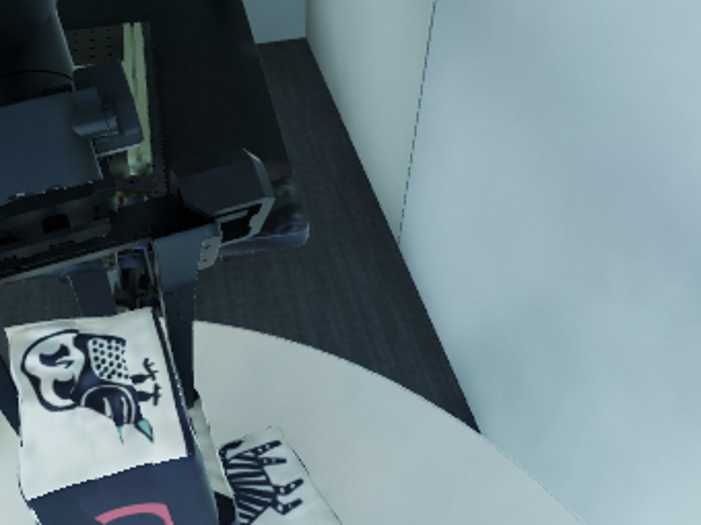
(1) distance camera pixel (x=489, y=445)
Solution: approximately 22.3 in
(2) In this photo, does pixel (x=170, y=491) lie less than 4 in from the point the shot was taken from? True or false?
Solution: false
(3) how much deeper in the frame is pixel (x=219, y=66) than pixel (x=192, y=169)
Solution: approximately 27.3 in
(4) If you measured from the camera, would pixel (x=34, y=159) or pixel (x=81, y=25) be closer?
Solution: pixel (x=34, y=159)
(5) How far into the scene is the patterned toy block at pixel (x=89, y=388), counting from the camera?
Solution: approximately 9.6 in
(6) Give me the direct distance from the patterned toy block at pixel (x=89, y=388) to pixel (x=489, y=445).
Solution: approximately 15.6 in
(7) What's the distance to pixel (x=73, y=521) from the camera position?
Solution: approximately 9.0 in
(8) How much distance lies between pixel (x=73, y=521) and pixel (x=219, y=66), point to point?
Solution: approximately 33.3 in
